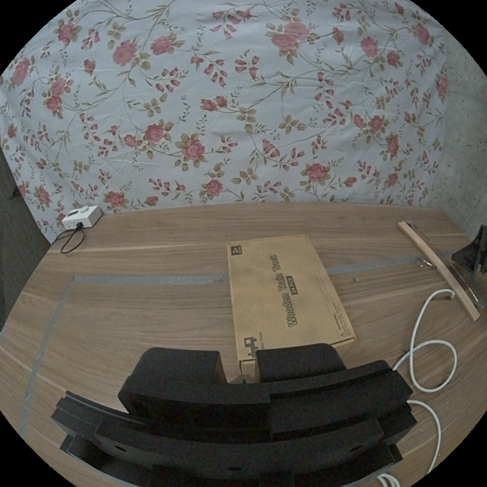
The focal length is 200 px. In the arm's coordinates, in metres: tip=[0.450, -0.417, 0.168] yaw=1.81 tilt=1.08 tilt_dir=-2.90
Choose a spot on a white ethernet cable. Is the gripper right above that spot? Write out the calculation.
White ethernet cable: at (411, 350)
Spot straight below the gripper: (246, 394)
Offset right in the image ≈ 0.244 m
Offset up in the image ≈ 0.006 m
Image right, in the arm's axes = (cos(yaw), sin(yaw)) = (cos(1.81), sin(1.81)) = (-0.237, 0.972)
Image up, in the arm's axes = (-sin(yaw), cos(yaw)) = (-0.972, -0.237)
Move = offset right × image right + offset up × image up = 0.244 × (-0.237, 0.972) + 0.006 × (-0.972, -0.237) = (-0.064, 0.236) m
Target = tip + move = (0.450, -0.417) + (-0.064, 0.236) = (0.386, -0.181) m
Distance to move = √((-0.064)² + 0.236²) = 0.245 m
Lined up (within 0.02 m)? 0.245 ≥ 0.02, so no
